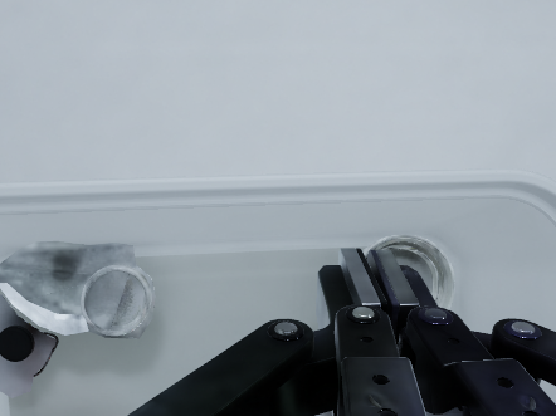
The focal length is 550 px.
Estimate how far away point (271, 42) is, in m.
0.16
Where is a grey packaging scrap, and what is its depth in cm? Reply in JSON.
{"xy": [39, 272], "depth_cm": 14.9}
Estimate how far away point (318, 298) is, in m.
0.15
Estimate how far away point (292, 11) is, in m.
0.16
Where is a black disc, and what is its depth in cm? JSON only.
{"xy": [13, 343], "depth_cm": 15.1}
